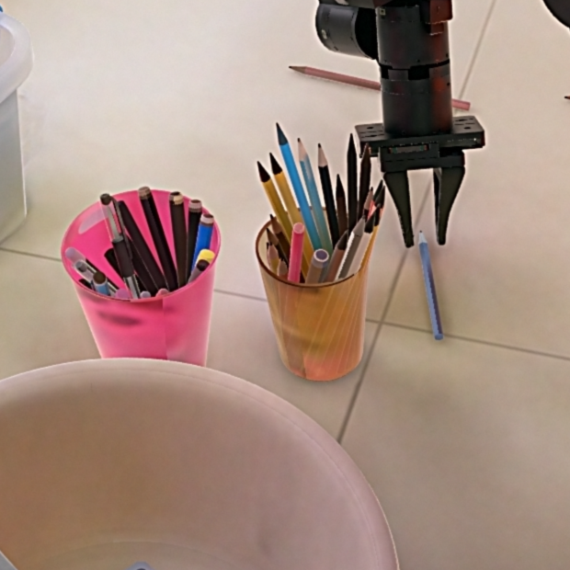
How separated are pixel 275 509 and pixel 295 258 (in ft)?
0.592

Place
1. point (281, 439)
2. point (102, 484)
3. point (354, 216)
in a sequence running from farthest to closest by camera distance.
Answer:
point (354, 216), point (102, 484), point (281, 439)

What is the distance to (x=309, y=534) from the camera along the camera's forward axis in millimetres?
1069

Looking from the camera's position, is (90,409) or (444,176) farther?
(444,176)

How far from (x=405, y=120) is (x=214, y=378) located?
326mm

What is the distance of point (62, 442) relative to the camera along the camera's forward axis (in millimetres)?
1108

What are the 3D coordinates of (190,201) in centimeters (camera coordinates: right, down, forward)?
(-7.0, -6.1, 120.1)

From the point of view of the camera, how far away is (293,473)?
1.064 metres

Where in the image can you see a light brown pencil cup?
[335,328]

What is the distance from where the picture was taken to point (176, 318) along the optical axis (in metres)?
1.176

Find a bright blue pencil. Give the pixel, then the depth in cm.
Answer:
(300,188), 121.0 cm

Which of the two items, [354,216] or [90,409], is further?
[354,216]

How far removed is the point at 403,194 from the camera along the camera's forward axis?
1313 millimetres

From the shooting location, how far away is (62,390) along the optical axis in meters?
1.088

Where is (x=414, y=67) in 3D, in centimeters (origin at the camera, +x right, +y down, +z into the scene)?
(10.3, -17.3, 129.0)

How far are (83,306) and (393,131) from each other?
0.295 m

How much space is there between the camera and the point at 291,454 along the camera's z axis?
1058 millimetres

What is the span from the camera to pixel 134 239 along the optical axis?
4.043 ft

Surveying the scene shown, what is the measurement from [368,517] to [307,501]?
7.5 centimetres
